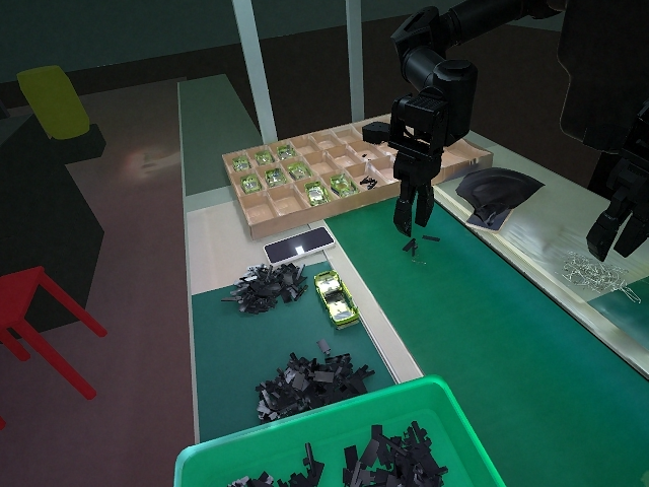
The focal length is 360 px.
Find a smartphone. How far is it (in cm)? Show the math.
Location: (280, 255)
Edge pixels: (266, 257), (330, 234)
Span in the image = sqrt((330 - 266)**2 + (257 - 234)**2) = 68 px
True span ~ 15.9 cm
Depth = focal length * true span / span in the image = 360 * 15.9 / 68 = 84.2 cm
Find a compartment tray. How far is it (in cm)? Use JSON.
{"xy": [279, 203], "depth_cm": 101.5}
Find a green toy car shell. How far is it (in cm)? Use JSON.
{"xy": [348, 317], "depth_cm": 66.7}
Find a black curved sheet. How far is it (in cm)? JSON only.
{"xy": [494, 190], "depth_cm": 86.6}
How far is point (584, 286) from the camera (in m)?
0.671
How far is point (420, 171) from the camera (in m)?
0.673
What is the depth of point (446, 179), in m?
1.011
